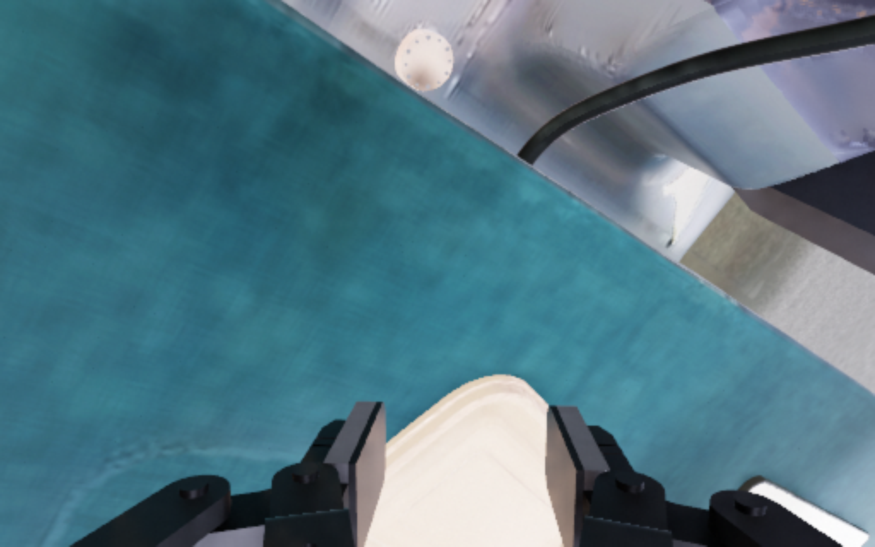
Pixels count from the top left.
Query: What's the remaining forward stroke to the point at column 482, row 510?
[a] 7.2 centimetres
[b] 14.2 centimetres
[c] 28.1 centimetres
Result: [b]
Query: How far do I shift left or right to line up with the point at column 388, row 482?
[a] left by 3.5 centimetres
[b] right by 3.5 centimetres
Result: [a]
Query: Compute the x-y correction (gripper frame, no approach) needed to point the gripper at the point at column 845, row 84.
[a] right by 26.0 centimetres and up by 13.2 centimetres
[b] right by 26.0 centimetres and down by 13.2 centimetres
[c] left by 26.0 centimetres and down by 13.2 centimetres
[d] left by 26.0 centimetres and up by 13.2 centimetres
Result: [a]
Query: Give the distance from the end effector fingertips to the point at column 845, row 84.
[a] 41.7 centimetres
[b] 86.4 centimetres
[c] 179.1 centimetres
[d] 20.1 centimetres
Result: [a]
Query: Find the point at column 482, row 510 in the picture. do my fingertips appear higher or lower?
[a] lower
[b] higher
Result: [b]
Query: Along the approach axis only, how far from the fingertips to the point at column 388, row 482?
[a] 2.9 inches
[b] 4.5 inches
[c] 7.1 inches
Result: [b]
